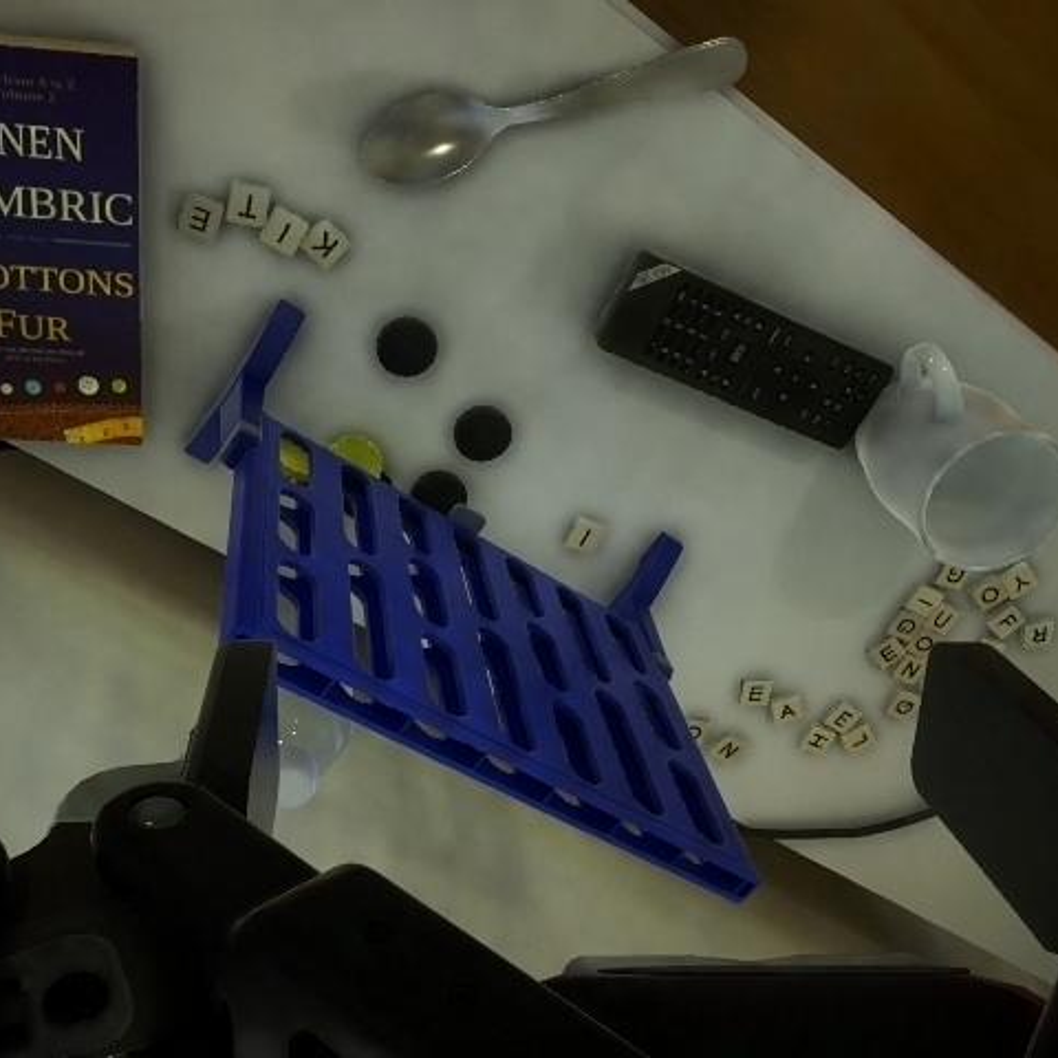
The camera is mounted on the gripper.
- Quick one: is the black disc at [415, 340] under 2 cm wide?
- no
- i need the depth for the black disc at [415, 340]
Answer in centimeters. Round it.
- 64 cm
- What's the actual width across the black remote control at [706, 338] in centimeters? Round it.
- 6 cm
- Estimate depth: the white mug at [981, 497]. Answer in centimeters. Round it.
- 68 cm
